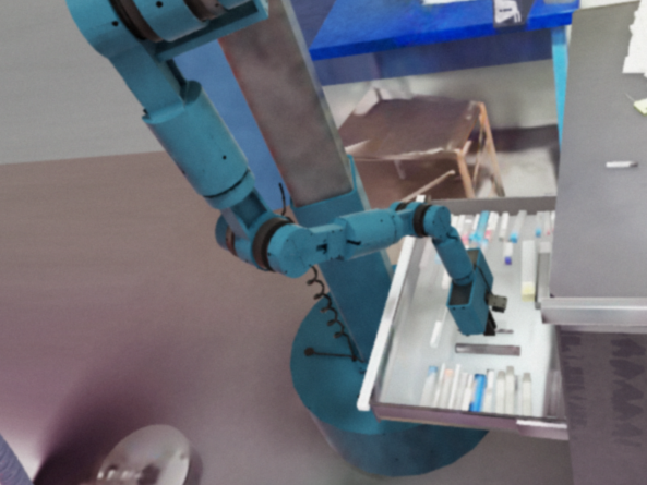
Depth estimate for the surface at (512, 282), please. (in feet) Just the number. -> 4.5
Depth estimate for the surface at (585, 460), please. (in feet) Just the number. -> 3.4
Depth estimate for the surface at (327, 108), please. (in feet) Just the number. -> 4.2
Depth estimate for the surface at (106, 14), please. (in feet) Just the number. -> 2.2
